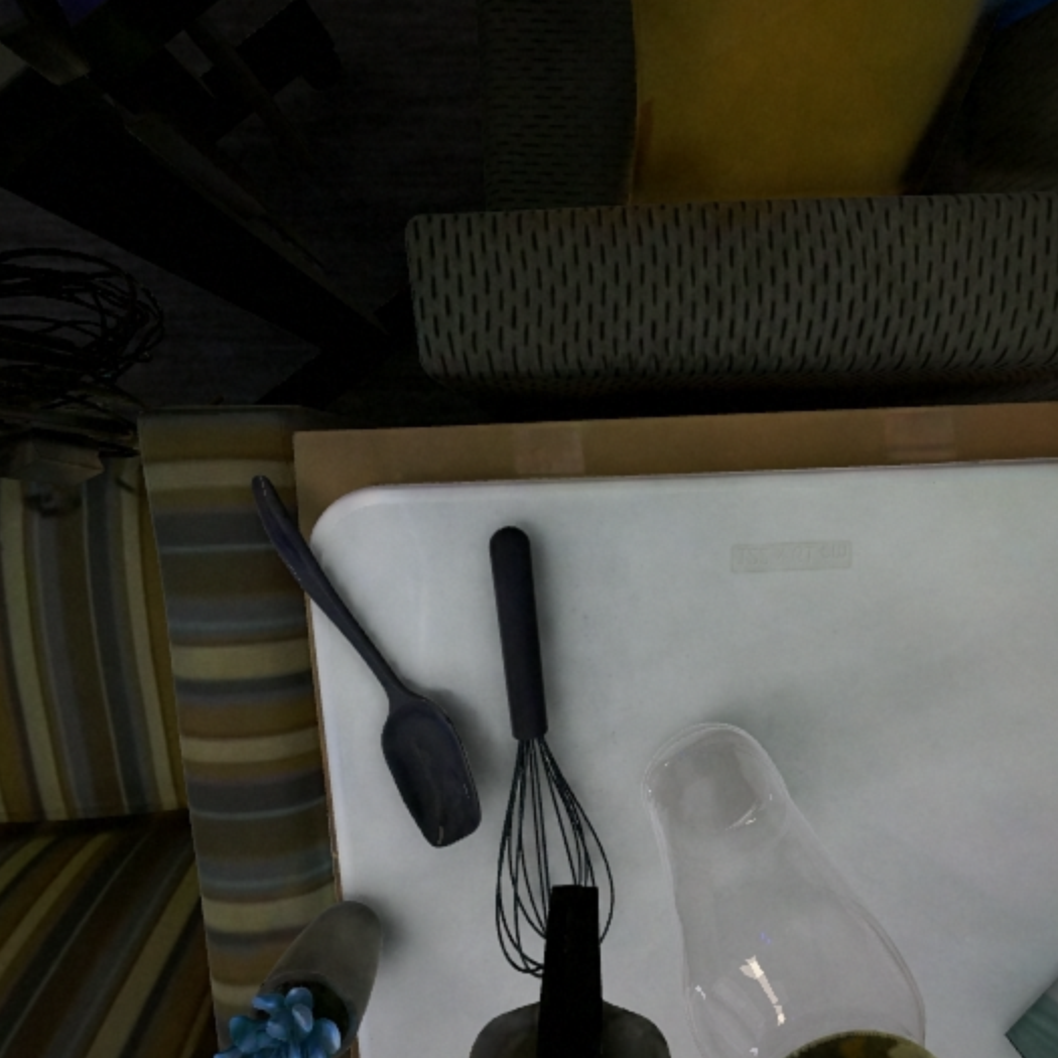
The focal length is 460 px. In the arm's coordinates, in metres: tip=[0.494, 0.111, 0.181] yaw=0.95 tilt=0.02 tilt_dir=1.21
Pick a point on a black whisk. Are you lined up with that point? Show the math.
Black whisk: pixel (524, 670)
Where the gripper would land: (577, 650)
Offset right in the picture ≈ -0.031 m
Offset up in the picture ≈ 0.000 m
Picture right, in the arm's axes = (cos(yaw), sin(yaw)) = (cos(0.95), sin(0.95)) = (0.582, 0.813)
Picture up, in the arm's axes = (-sin(yaw), cos(yaw)) = (-0.813, 0.582)
Move = offset right · picture right + offset up · picture up = -0.031 · (0.582, 0.813) + 0.000 · (-0.813, 0.582) = (-0.018, -0.025) m
New position = tip + move = (0.494, 0.111) + (-0.018, -0.025) = (0.476, 0.086) m
Distance to move = √((-0.018)² + (-0.025)²) = 0.031 m
Lined up (within 0.02 m)? 0.031 ≥ 0.02, so no
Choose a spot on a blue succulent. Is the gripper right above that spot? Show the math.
Blue succulent: pixel (269, 1050)
Where the gripper would land: (577, 650)
Offset right in the picture ≈ -0.161 m
Offset up in the picture ≈ -0.186 m
Picture right, in the arm's axes = (cos(yaw), sin(yaw)) = (cos(0.95), sin(0.95)) = (0.582, 0.813)
Picture up, in the arm's axes = (-sin(yaw), cos(yaw)) = (-0.813, 0.582)
Move = offset right · picture right + offset up · picture up = -0.161 · (0.582, 0.813) + (-0.186) · (-0.813, 0.582) = (0.058, -0.239) m
New position = tip + move = (0.494, 0.111) + (0.058, -0.239) = (0.552, -0.128) m
Distance to move = √(0.058² + (-0.239)²) = 0.246 m
Lined up (within 0.02 m)? 0.246 ≥ 0.02, so no
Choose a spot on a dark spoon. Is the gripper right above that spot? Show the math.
Dark spoon: pixel (436, 750)
Where the gripper would land: (577, 650)
Offset right in the picture ≈ -0.090 m
Offset up in the picture ≈ -0.062 m
Picture right, in the arm's axes = (cos(yaw), sin(yaw)) = (cos(0.95), sin(0.95)) = (0.582, 0.813)
Picture up, in the arm's axes = (-sin(yaw), cos(yaw)) = (-0.813, 0.582)
Move = offset right · picture right + offset up · picture up = -0.090 · (0.582, 0.813) + (-0.062) · (-0.813, 0.582) = (-0.002, -0.109) m
New position = tip + move = (0.494, 0.111) + (-0.002, -0.109) = (0.492, 0.002) m
Distance to move = √((-0.002)² + (-0.109)²) = 0.109 m
Lined up (within 0.02 m)? 0.109 ≥ 0.02, so no
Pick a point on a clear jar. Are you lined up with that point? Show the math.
Clear jar: pixel (768, 897)
Where the gripper would land: (577, 650)
Offset right in the picture ≈ 0.071 m
Offset up in the picture ≈ -0.048 m
Picture right, in the arm's axes = (cos(yaw), sin(yaw)) = (cos(0.95), sin(0.95)) = (0.582, 0.813)
Picture up, in the arm's axes = (-sin(yaw), cos(yaw)) = (-0.813, 0.582)
Move = offset right · picture right + offset up · picture up = 0.071 · (0.582, 0.813) + (-0.048) · (-0.813, 0.582) = (0.080, 0.030) m
New position = tip + move = (0.494, 0.111) + (0.080, 0.030) = (0.574, 0.141) m
Distance to move = √(0.080² + 0.030²) = 0.085 m
Lined up (within 0.02 m)? 0.085 ≥ 0.02, so no
